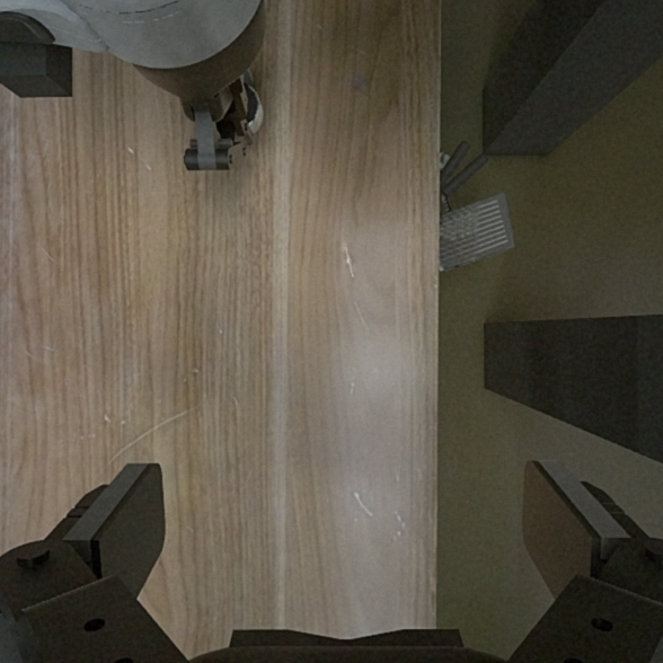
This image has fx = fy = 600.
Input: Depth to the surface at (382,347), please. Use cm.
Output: The distance from the camera to the surface at (382,347) comes out to 43.2 cm.
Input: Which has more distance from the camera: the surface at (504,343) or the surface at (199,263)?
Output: Given the surface at (199,263) and the surface at (504,343), the farther one from the lens is the surface at (504,343).
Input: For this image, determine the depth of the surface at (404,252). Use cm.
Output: Along the camera's viewing axis, the surface at (404,252) is 43.1 cm out.
